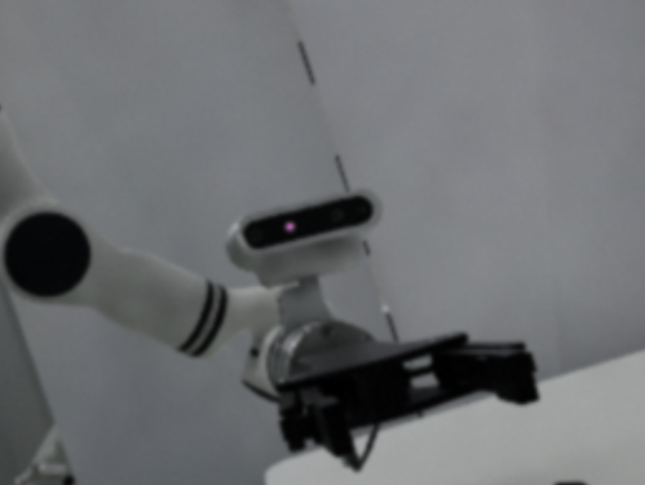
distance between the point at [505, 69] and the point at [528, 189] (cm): 13.6
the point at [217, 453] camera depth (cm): 85.8
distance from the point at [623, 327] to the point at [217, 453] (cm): 47.9
